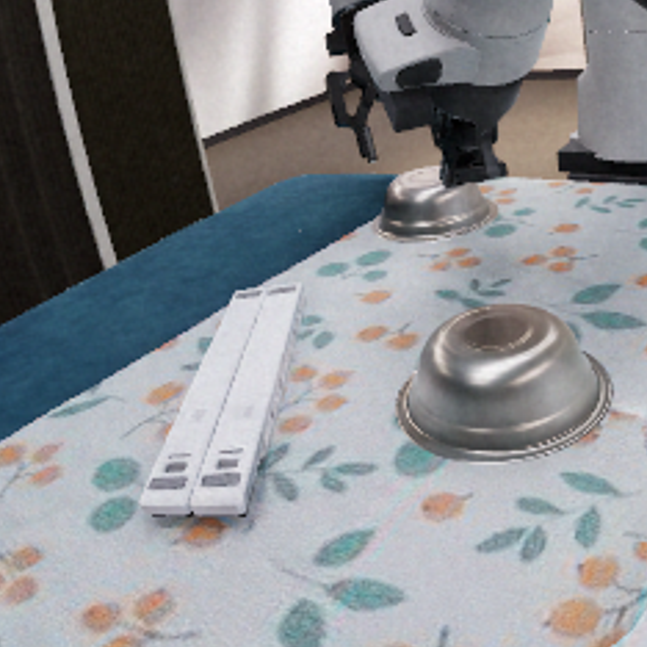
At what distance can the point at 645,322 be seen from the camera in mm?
446

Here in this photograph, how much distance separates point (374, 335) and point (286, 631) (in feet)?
0.859

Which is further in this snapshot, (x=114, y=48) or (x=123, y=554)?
(x=114, y=48)

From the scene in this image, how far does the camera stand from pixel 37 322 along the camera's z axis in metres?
0.675

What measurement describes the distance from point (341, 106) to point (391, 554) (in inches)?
20.40

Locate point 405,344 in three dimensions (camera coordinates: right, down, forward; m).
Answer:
(0.057, 0.015, 0.496)

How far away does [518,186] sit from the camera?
74.3 cm

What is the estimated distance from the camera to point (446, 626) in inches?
10.95

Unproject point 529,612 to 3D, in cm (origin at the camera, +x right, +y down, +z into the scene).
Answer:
(8.2, 12.4, 27.3)

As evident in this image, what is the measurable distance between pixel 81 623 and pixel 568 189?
61.5 centimetres

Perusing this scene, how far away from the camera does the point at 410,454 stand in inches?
15.22

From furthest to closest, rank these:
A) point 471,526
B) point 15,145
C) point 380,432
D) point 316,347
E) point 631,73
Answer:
point 15,145 → point 631,73 → point 316,347 → point 380,432 → point 471,526

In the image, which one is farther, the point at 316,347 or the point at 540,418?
the point at 316,347

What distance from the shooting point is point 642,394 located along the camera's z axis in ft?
1.248

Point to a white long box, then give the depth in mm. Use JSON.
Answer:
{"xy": [228, 452], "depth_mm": 399}

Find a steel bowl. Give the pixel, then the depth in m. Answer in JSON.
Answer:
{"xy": [410, 194], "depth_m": 0.662}

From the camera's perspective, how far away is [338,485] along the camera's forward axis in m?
0.377

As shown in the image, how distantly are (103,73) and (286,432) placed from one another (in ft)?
3.797

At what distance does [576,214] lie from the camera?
2.098 feet
